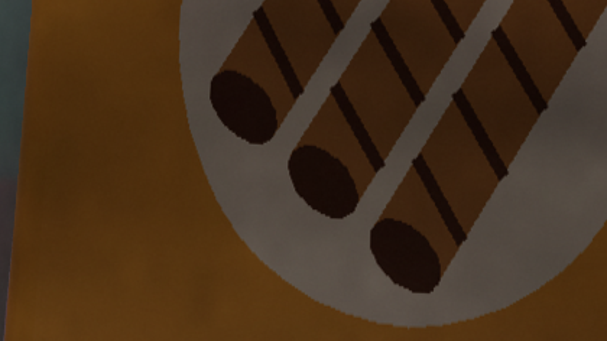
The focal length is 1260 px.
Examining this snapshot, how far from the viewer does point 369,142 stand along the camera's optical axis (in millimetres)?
135

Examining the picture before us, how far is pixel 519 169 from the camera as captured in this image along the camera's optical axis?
0.435ft

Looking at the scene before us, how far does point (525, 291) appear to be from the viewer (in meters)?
0.13

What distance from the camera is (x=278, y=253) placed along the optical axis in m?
0.13

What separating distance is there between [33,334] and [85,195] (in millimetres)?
15

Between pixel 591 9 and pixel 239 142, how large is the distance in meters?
0.04

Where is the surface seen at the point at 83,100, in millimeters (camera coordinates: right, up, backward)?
(-24, 8, -138)

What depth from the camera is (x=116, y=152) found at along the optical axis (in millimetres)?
137

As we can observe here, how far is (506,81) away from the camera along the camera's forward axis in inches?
5.30

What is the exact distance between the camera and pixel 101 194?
0.14m

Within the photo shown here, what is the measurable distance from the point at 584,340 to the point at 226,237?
0.128 ft

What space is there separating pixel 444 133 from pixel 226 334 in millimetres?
31

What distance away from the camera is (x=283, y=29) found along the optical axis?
0.452ft

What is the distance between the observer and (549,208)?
0.432 ft

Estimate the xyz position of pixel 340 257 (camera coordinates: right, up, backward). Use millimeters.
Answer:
(4, -9, -132)

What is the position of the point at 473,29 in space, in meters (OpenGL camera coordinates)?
(0.018, 0.015, -0.136)

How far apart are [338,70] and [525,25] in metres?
0.02

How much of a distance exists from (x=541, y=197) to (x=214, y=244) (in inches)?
1.37
